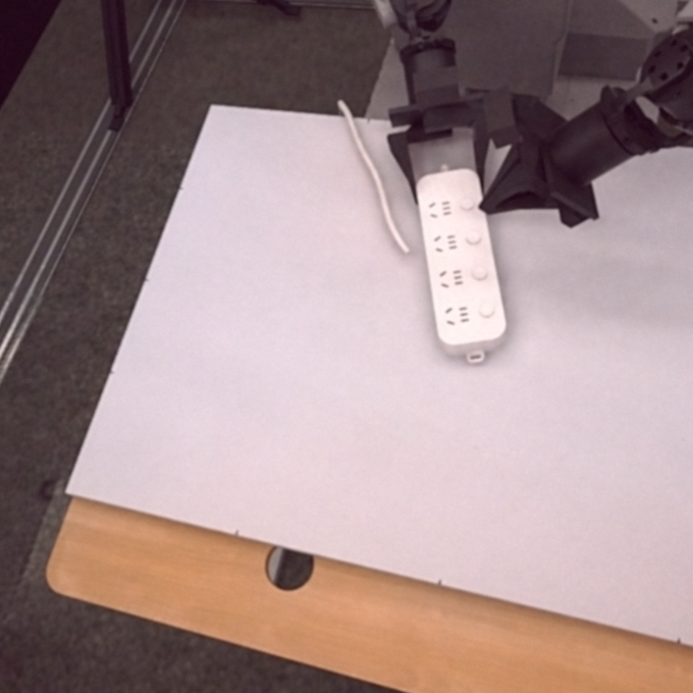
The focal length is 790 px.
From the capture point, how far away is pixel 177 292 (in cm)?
89.2

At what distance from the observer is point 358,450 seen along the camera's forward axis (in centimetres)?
78.5

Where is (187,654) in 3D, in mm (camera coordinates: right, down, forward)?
(-273, 528, 1368)

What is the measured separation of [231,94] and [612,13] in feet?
2.974

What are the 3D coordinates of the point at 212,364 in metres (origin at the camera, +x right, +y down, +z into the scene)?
(-0.144, 0.019, 0.850)

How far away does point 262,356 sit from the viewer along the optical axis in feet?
2.767

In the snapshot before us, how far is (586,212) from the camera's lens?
0.697 metres

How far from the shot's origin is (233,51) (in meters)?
1.889

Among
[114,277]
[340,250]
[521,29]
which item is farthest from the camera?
[114,277]

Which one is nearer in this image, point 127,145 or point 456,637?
point 456,637

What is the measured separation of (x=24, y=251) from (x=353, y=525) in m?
1.298

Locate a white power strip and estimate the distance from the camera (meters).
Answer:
(470,315), 0.786 meters

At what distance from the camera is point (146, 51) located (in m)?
1.912

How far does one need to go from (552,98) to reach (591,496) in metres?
0.880

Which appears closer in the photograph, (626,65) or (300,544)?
(300,544)

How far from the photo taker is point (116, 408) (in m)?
0.849

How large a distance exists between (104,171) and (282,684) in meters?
1.171

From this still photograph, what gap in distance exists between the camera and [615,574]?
70.2 cm
